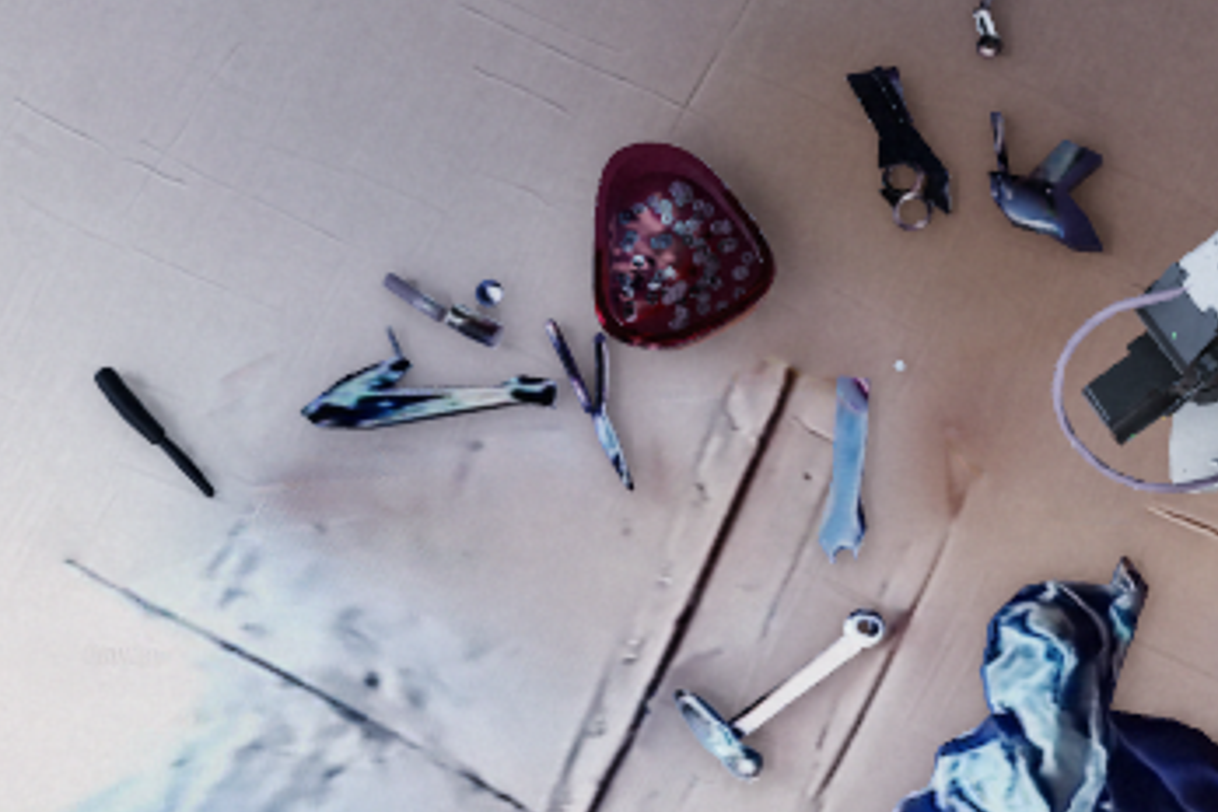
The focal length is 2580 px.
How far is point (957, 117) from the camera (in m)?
2.405
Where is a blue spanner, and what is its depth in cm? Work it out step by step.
Location: (841, 498)
Endpoints: (841, 548), (861, 378)
Size in pixels = √((861 - 841)² + (548 - 378)²) = 171 px
True size ≈ 16.0 cm
Depth = focal length × true size / size in pixels = 2580 × 16.0 / 171 = 241.4 cm
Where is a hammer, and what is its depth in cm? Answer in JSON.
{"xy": [726, 743], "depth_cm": 225.2}
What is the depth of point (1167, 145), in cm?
237.2
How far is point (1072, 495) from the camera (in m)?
2.299
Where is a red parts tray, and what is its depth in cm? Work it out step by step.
Location: (708, 253)
Endpoints: (684, 151), (684, 349)
Size in pixels = 349 - 151 = 198 px
True size ≈ 19.0 cm
Depth = focal length × true size / size in pixels = 2580 × 19.0 / 198 = 247.6 cm
